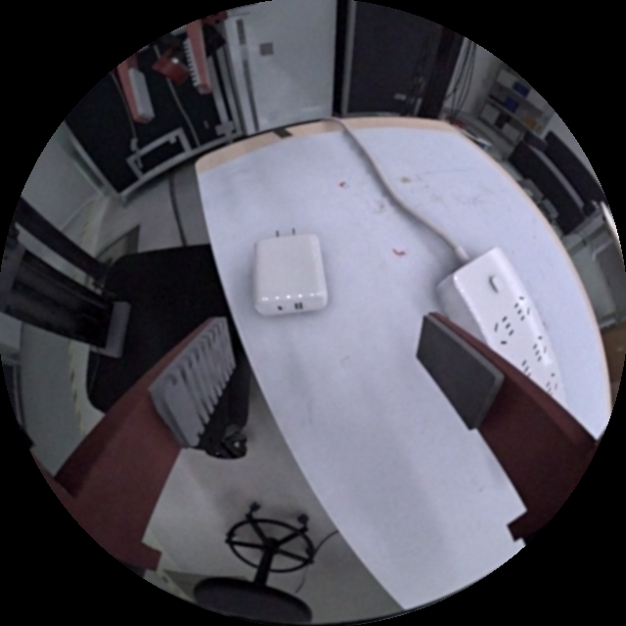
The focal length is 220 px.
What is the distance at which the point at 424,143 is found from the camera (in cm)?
24.3

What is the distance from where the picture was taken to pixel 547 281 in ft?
0.552

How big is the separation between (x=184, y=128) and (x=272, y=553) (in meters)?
2.162

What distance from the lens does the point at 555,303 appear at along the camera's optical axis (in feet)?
0.519

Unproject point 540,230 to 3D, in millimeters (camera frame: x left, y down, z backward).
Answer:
(-378, -138, -198)

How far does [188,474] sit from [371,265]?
1.011m

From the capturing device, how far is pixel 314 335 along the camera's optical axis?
0.498 ft

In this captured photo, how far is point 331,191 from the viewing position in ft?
0.643

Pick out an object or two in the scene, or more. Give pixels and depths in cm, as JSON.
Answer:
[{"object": "stool", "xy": [268, 546], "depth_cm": 44.5}, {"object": "white power strip cord", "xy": [427, 223], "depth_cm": 16.8}, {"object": "white usb wall charger", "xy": [303, 287], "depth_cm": 13.2}]

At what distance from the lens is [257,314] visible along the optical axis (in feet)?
0.515

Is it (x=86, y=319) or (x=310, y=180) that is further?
(x=86, y=319)

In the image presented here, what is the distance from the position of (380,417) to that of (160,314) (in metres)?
0.592

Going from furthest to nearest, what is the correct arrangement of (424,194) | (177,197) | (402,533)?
(177,197), (424,194), (402,533)

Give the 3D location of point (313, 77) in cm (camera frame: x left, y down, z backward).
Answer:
(-0.3, -156.7, -83.3)

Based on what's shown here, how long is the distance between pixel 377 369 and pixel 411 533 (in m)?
0.154

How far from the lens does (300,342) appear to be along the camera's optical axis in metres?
0.150

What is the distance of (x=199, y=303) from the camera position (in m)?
0.503

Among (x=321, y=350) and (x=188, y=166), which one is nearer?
(x=321, y=350)
